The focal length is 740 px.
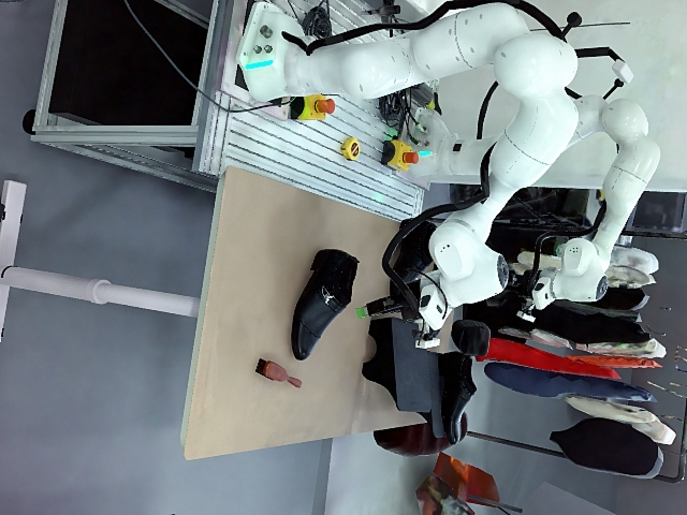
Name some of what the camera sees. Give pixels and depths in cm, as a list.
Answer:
- black shoe (320,305): 172.2 cm
- shoe brush (277,373): 165.1 cm
- emergency stop button (400,155): 224.7 cm

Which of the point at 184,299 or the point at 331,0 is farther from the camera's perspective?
the point at 331,0

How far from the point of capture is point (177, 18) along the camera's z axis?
2216mm

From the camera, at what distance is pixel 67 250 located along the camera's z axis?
2.244 meters

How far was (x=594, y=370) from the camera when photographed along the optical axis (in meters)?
2.828

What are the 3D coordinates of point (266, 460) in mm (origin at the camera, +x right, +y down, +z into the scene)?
(-328, 869, 3173)

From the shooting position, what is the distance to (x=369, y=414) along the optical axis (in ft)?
6.818

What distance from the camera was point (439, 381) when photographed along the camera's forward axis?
225.1 cm

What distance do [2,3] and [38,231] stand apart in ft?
2.062

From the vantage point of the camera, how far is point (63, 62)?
1976 mm

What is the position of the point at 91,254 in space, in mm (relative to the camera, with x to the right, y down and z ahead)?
(-787, -8, 2321)

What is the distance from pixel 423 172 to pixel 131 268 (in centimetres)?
101.1

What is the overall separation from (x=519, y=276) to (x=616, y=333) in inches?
35.51

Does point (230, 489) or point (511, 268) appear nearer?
point (230, 489)

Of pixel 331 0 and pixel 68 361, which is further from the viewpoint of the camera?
pixel 68 361

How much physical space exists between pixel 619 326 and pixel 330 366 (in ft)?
4.965

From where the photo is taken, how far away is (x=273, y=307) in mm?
1666

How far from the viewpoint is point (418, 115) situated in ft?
7.822
